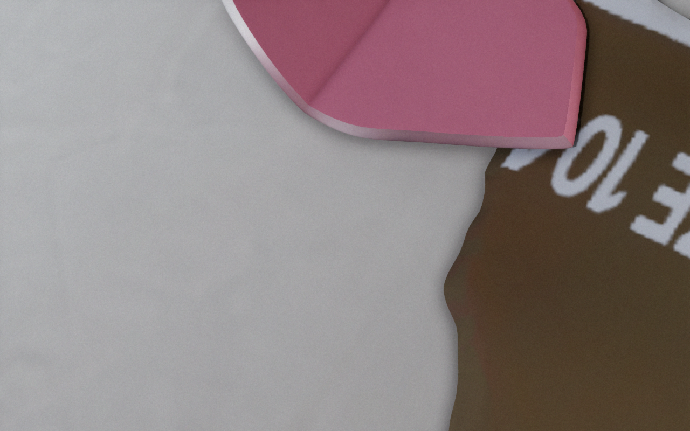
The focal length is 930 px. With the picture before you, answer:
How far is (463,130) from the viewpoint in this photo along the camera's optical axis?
326mm

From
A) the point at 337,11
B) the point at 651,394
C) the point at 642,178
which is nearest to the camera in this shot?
the point at 651,394

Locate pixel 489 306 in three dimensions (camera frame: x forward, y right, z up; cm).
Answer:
(31.4, 4.9, -3.1)

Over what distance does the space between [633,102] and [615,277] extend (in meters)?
0.06

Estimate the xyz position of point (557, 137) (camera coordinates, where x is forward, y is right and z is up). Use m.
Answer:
(0.320, 0.073, 0.027)

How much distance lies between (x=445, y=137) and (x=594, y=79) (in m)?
0.06

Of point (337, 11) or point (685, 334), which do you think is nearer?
point (685, 334)

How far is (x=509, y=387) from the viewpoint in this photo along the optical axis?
0.30m

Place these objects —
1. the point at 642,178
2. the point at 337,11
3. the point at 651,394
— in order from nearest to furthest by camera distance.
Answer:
the point at 651,394 < the point at 642,178 < the point at 337,11

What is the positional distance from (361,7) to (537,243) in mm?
110

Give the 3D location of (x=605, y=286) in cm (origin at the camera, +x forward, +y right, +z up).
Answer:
(31.2, 8.7, -2.4)

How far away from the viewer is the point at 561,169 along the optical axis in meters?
0.33

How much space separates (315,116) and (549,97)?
84mm

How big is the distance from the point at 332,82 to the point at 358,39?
0.02 meters

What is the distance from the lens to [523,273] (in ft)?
1.04

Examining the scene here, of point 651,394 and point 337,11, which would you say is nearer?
point 651,394

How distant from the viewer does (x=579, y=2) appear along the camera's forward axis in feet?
1.12

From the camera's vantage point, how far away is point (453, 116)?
32.8 centimetres

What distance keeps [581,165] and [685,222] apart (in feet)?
0.13

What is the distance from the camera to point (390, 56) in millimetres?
343

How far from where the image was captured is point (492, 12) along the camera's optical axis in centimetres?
34.0

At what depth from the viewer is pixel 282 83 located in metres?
0.34
